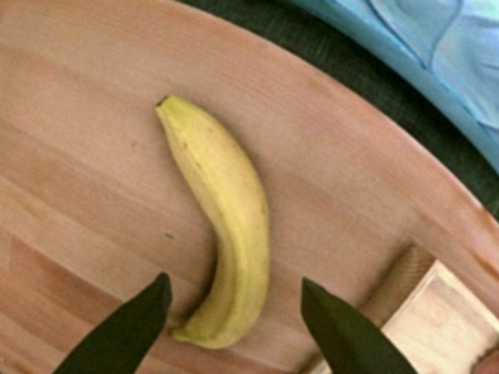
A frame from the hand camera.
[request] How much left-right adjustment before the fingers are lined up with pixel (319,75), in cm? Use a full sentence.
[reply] To line the gripper up with pixel (319,75), it needs to move 5.4 cm to the right.
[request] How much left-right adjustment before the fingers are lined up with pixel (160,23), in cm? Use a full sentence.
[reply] To line the gripper up with pixel (160,23), it needs to move 5.0 cm to the left.
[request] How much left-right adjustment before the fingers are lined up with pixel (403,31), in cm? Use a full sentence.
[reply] To line the gripper up with pixel (403,31), it needs to move 23.8 cm to the right.
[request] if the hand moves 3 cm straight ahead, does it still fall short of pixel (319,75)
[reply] yes
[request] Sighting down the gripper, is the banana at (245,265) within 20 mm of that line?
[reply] yes
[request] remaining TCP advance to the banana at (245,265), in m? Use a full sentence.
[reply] Measured along the approach axis, the fingertips are short of the banana at (245,265) by 0.011 m.
